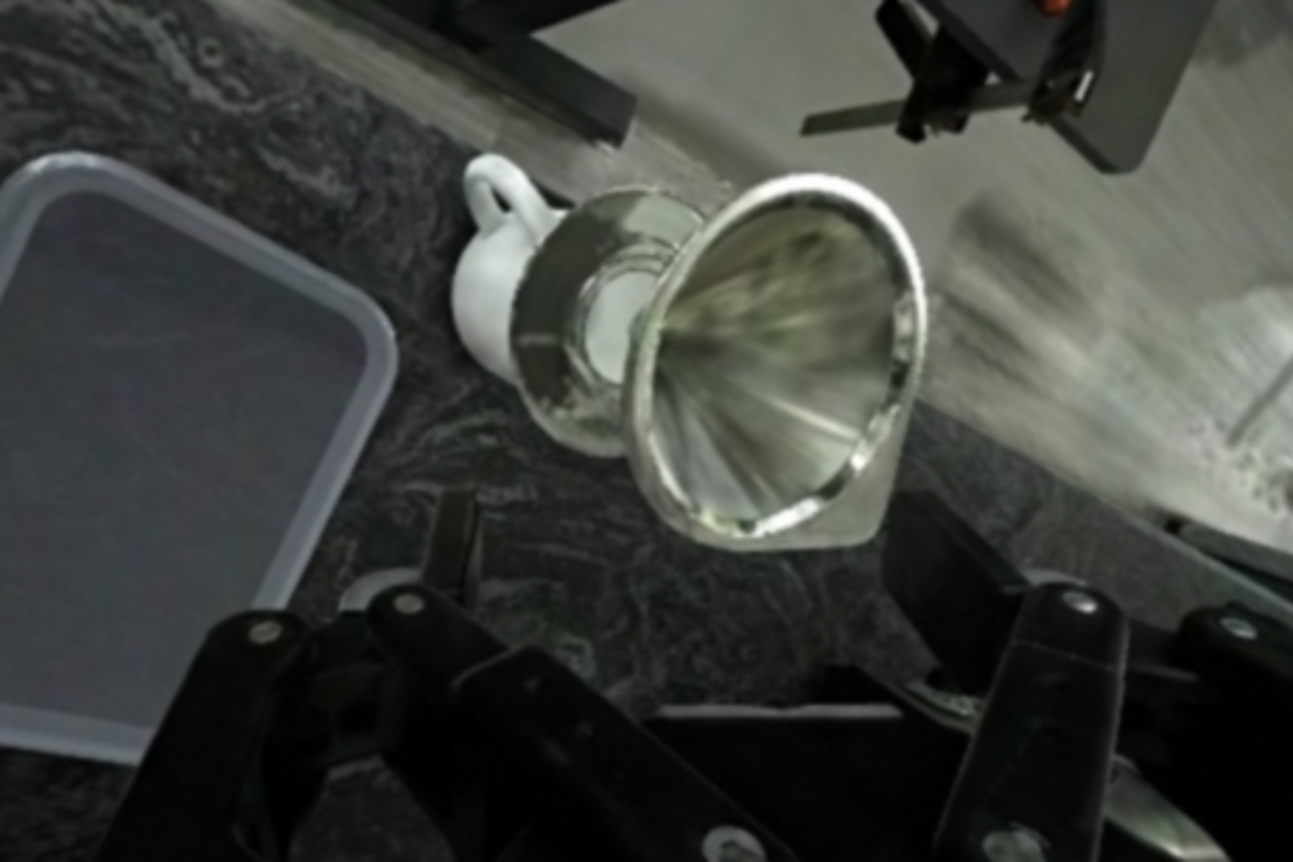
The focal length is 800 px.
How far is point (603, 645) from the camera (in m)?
0.460
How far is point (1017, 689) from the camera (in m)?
0.090
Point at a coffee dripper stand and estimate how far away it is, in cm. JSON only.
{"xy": [594, 236], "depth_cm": 27.8}
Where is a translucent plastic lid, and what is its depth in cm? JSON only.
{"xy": [135, 331], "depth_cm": 30.1}
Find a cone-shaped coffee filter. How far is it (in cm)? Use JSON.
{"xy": [726, 432], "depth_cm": 27.2}
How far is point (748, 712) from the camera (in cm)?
9.8
